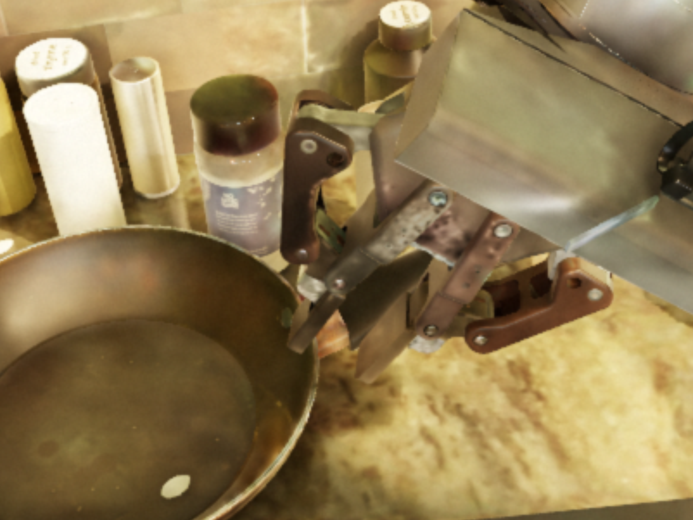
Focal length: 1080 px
the white spice shaker seen at 92,197 vs pixel 408,453 depth delta ... 8.3 cm
the silver spice shaker seen at 137,82 range from camera ... 58.2 cm
est. distance pixel 408,453 to the white spice shaker seen at 92,197 ... 22.0 cm
closer to camera (pixel 458,113 vs pixel 78,2) ... pixel 458,113
Euclidean distance the silver spice shaker seen at 137,82 to pixel 78,2 ... 5.7 cm
measured depth of pixel 652,301 ... 55.3 cm
sensor-to-pixel 123,323 distance ... 55.0 cm
